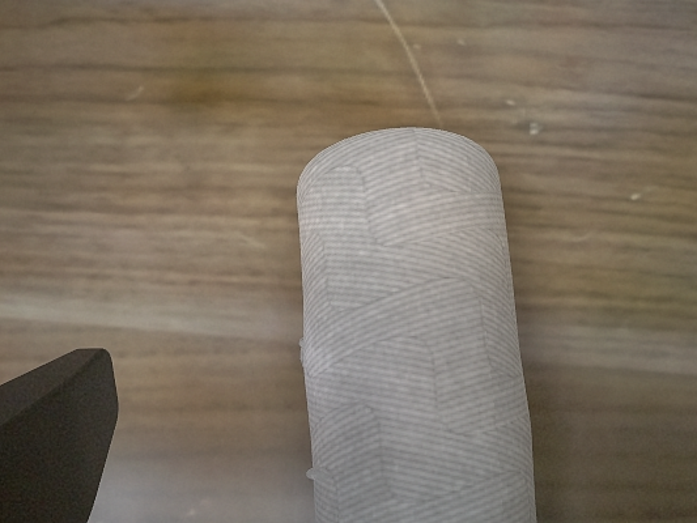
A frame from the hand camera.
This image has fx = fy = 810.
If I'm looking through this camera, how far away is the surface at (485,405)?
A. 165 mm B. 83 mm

A.

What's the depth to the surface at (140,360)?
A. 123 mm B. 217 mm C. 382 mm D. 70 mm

B.

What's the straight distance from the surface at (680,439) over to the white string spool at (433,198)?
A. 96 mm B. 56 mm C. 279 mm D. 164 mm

A.

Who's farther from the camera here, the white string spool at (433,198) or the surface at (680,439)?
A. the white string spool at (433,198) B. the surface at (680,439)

B.

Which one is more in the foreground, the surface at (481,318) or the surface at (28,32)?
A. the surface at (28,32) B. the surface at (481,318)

B.

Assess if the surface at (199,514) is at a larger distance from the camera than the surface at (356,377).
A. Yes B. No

A.

